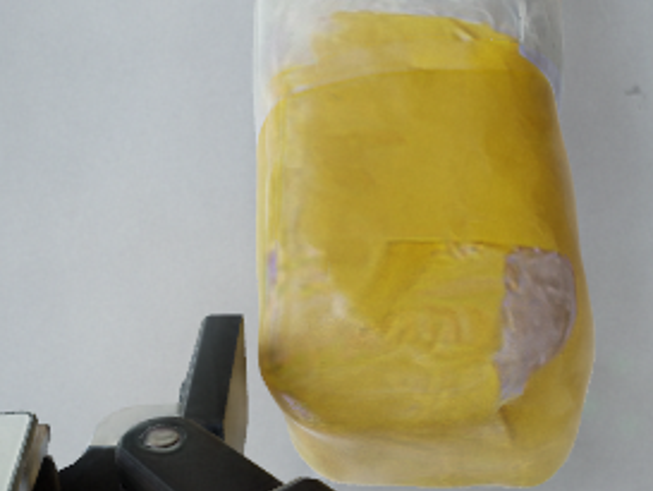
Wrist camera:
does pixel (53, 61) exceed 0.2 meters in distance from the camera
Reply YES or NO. YES
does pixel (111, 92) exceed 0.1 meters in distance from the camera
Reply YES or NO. YES
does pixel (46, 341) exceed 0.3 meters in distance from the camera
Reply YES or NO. NO
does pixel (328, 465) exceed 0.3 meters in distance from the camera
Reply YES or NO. NO
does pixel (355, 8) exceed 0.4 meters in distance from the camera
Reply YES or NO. NO
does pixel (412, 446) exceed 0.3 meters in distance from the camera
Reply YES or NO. NO
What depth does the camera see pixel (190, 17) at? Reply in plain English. The photo places pixel (190, 17) at a depth of 0.269 meters.
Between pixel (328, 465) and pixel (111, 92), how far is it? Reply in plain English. In the real scene, pixel (111, 92) and pixel (328, 465) are separated by 0.128 meters, point to point.
